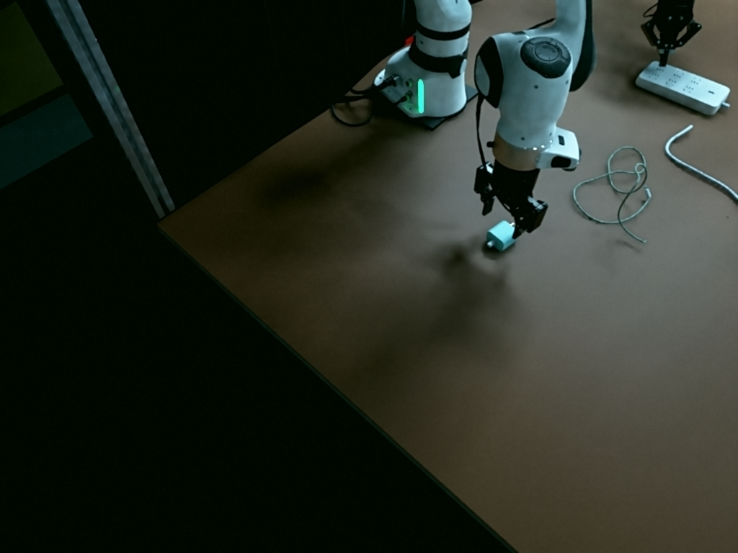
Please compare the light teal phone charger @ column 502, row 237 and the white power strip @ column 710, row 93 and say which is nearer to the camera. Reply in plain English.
Between the light teal phone charger @ column 502, row 237 and the white power strip @ column 710, row 93, the lens is nearest to the light teal phone charger.
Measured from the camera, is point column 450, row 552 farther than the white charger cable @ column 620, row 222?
Yes
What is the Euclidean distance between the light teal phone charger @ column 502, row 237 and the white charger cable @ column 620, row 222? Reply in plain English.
Taking depth into account, the light teal phone charger @ column 502, row 237 and the white charger cable @ column 620, row 222 are 0.23 m apart.
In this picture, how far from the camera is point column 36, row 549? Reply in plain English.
Point column 36, row 549 sits 1.45 m from the camera.
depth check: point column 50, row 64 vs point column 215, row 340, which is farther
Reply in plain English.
Between point column 50, row 64 and point column 215, row 340, the more distant from the lens is point column 215, row 340.
